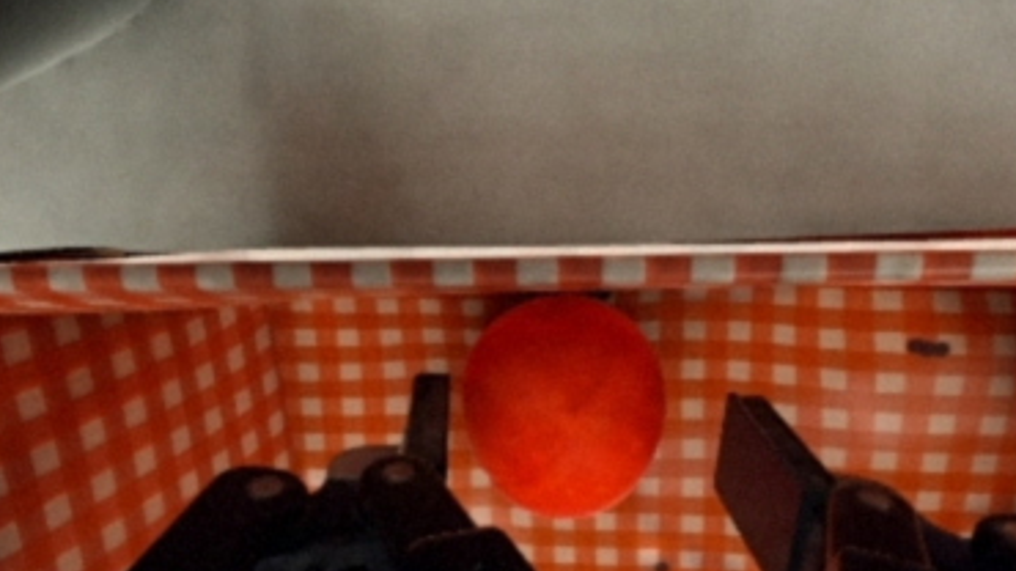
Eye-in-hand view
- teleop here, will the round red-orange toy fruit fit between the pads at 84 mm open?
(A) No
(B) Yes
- B
